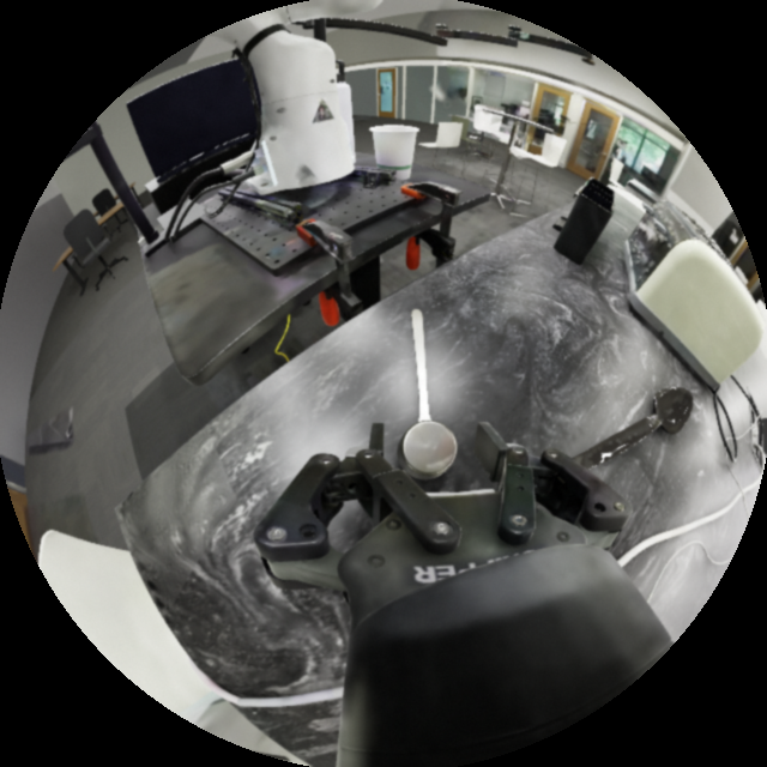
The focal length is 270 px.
Input: Camera view: the black cutlery holder near 589,215 left or right of the gripper? Reply in plain English.
Output: That's right.
Input: Camera view: the black spoon near 678,410 left or right of the gripper? Reply in plain English.
Output: That's right.
Input: Camera view: pixel 566,381 left or right of the gripper? Reply in plain English.
Output: That's right.
Input: Camera view: pixel 543,338 left or right of the gripper? Reply in plain English.
Output: That's right.
Input: Camera view: pixel 230,275 left or right of the gripper? Reply in plain English.
Output: That's left.
